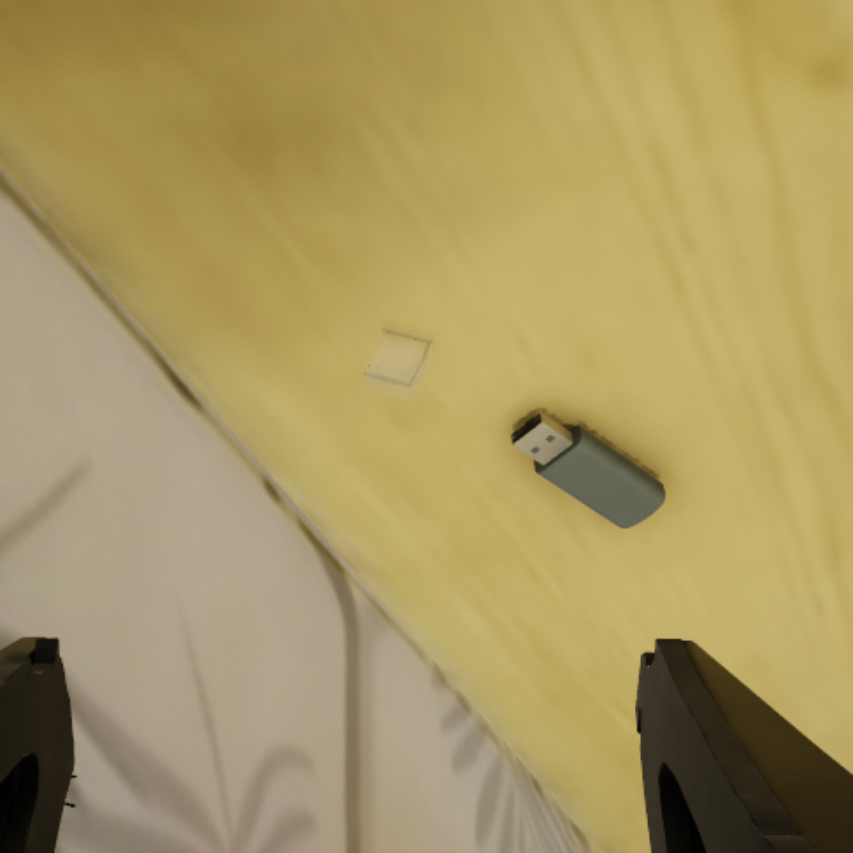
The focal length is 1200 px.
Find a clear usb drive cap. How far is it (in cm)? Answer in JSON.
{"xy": [409, 360], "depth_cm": 31.7}
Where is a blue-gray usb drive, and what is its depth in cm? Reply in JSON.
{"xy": [578, 473], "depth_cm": 34.3}
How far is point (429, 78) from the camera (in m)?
0.276
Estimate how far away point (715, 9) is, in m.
0.267
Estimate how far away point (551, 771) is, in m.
0.456
